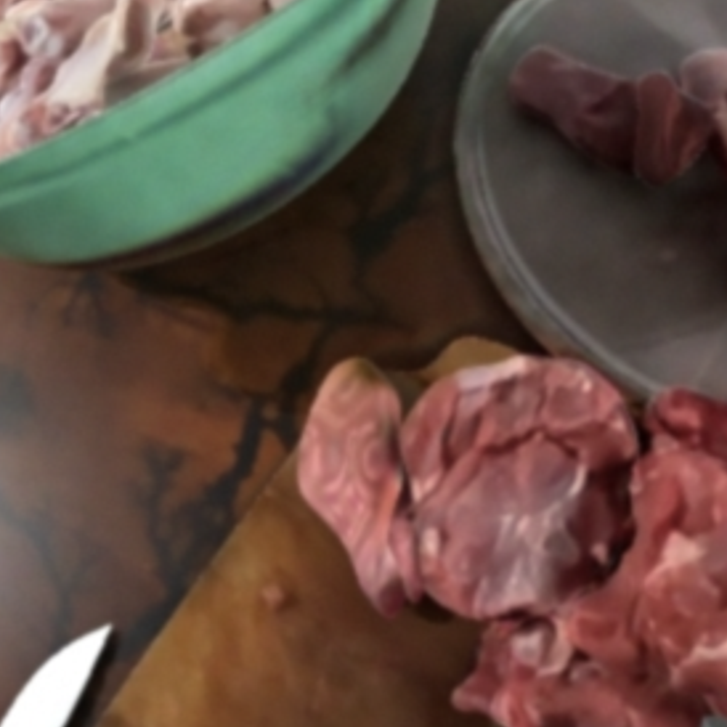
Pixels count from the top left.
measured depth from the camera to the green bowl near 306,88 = 23.7 centimetres
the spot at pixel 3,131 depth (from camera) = 27.1 centimetres
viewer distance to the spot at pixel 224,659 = 25.9 centimetres
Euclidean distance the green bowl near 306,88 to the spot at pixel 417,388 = 10.9 centimetres
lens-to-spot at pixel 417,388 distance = 27.7 centimetres
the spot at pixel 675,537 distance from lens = 20.2 centimetres
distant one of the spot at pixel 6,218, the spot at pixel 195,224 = the spot at pixel 195,224
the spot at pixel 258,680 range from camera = 25.4 centimetres
